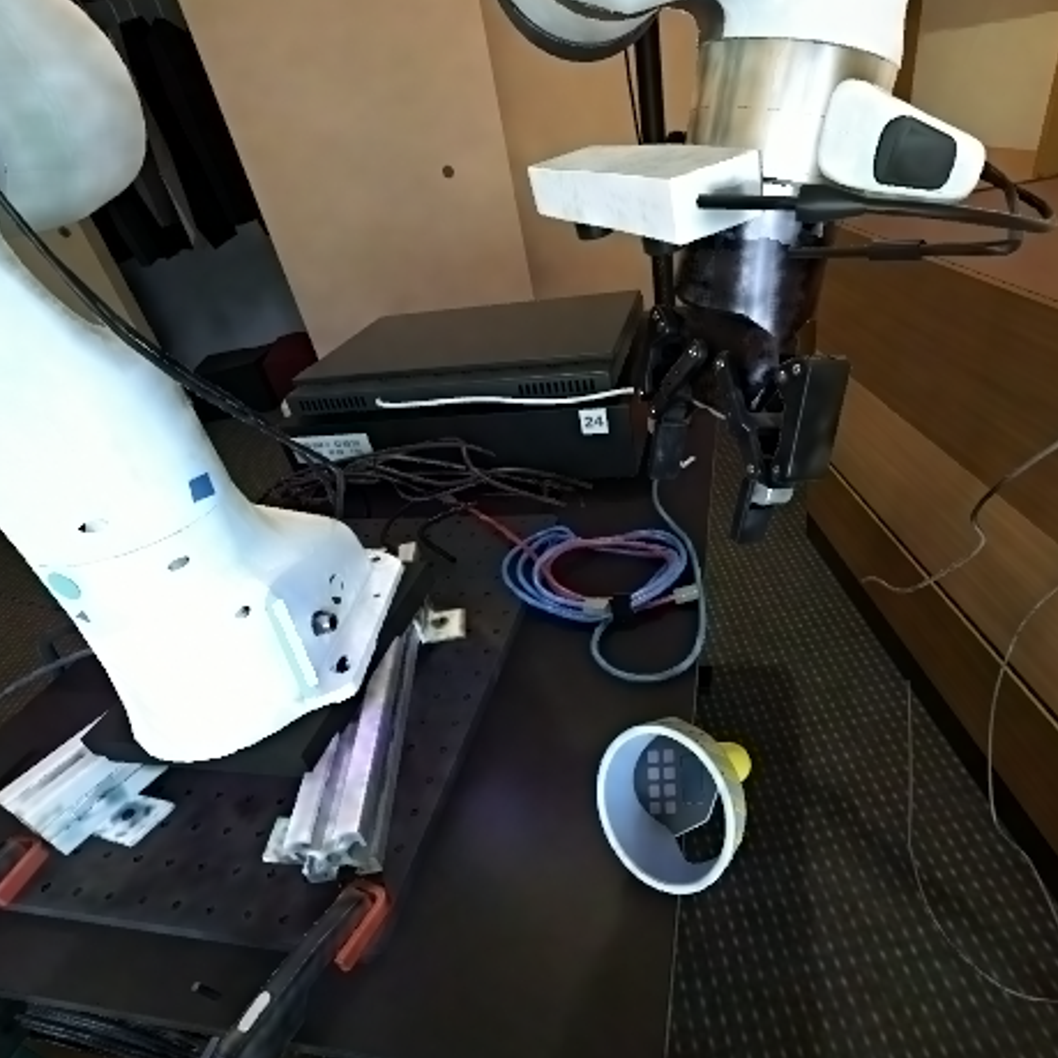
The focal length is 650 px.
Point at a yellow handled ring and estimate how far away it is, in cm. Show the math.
Pixel: (639, 810)
Opposite edges: (638, 875), (702, 731)
Size in pixels = √((702 - 638)² + (875 - 731)²) = 158 px
Actual size ≈ 8.8 cm
Depth = focal length × actual size / size in pixels = 650 × 8.8 / 158 = 36.2 cm
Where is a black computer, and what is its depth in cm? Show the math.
Pixel: (505, 363)
Opposite edges: (293, 378), (631, 343)
Size in pixels = √((631 - 293)² + (378 - 343)²) = 340 px
Actual size ≈ 40.8 cm
Depth = focal length × actual size / size in pixels = 650 × 40.8 / 340 = 78.0 cm
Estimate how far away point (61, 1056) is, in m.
0.636
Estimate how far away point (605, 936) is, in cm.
36.1
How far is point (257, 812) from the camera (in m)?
0.445
